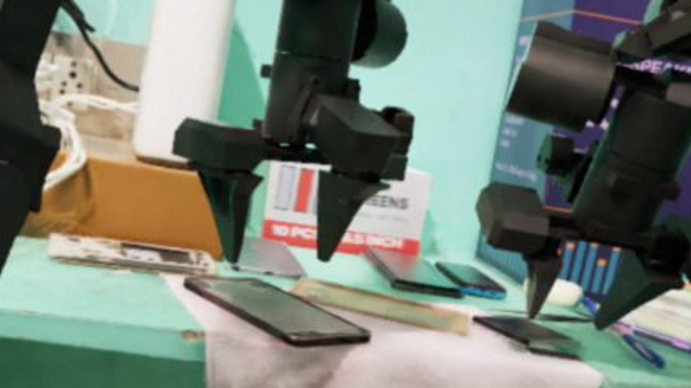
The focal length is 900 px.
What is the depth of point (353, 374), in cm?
64.8
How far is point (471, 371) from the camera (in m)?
0.664
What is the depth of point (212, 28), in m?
0.832
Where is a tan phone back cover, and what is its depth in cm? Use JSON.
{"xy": [406, 316], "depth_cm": 76.2}
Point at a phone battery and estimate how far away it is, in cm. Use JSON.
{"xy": [542, 337], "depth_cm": 75.2}
